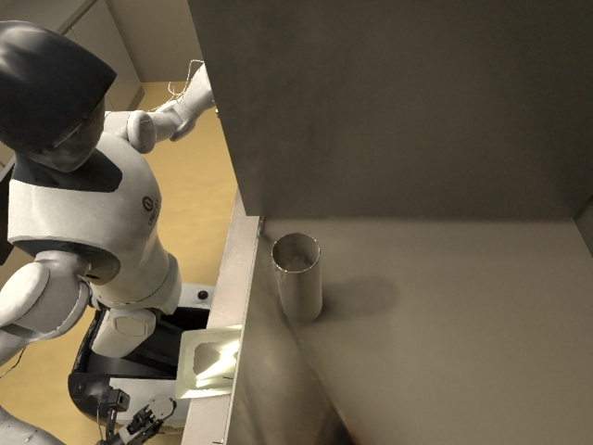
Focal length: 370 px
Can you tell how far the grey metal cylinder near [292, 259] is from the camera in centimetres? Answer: Approximately 40.7 cm.
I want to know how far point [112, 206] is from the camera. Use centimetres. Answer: Approximately 76.6 cm.
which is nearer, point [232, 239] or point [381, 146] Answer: Point [381, 146].
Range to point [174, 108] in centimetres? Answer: Approximately 119.9 cm.
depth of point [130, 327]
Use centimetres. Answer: Approximately 117.8 cm.
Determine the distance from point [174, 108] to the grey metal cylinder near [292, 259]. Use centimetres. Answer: Approximately 97.6 cm.
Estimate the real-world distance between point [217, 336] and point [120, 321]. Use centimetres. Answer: Approximately 38.1 cm.
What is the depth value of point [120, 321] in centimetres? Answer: Approximately 113.9 cm.
